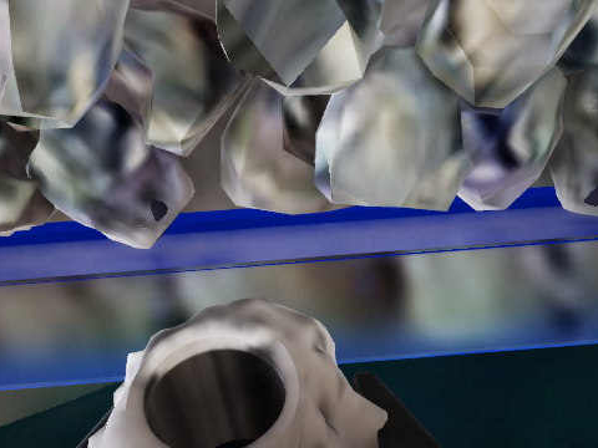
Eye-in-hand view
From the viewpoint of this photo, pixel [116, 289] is 170 millimeters away.
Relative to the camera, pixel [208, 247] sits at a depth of 205 millimeters.
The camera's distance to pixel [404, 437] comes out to 88 millimeters.
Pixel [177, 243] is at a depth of 217 millimeters.
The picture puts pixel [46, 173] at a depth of 181 millimeters.
